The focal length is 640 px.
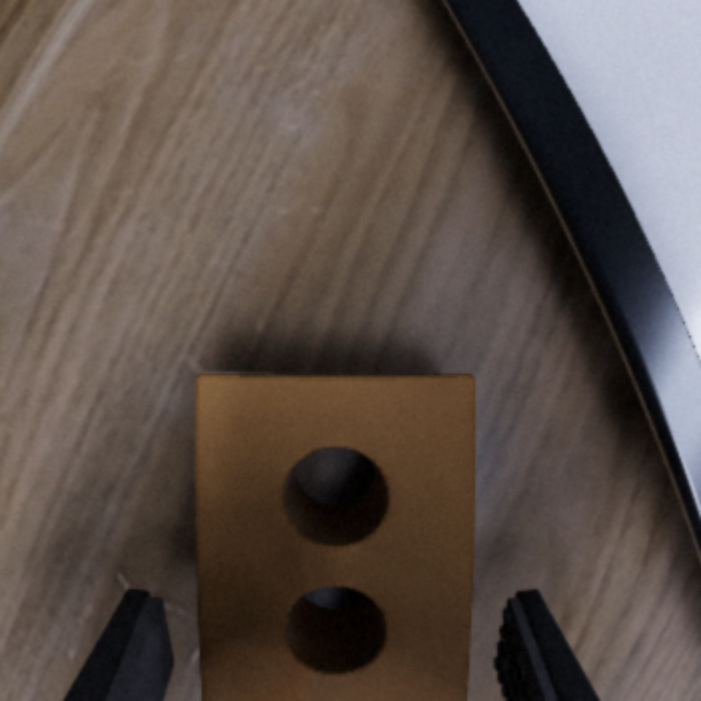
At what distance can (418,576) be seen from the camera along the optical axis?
0.12 metres

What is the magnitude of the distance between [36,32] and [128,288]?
0.278 ft

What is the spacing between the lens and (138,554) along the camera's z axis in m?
0.15

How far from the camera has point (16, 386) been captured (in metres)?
0.15

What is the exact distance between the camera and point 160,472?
154mm

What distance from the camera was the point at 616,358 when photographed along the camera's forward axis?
6.18 inches

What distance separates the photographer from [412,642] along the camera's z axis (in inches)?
4.59

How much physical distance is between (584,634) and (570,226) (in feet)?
0.36

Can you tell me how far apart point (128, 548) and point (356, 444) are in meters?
0.07

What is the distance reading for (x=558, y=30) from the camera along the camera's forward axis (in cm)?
12.8

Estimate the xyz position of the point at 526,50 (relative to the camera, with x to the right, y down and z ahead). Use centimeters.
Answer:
(4.0, -6.5, 12.6)

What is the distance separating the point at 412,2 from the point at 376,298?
0.276 feet

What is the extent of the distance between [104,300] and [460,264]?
91mm

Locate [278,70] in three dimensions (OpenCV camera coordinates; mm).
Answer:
(-19, -74, 157)

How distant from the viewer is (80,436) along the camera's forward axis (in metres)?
0.15

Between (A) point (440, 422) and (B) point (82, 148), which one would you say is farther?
(B) point (82, 148)

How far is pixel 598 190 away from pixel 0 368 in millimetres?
153

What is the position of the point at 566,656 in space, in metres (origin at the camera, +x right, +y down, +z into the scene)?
(0.038, 0.056, 0.102)

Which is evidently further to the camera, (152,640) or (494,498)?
(494,498)

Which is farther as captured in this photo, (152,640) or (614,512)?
(614,512)

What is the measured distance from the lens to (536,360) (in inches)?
6.16
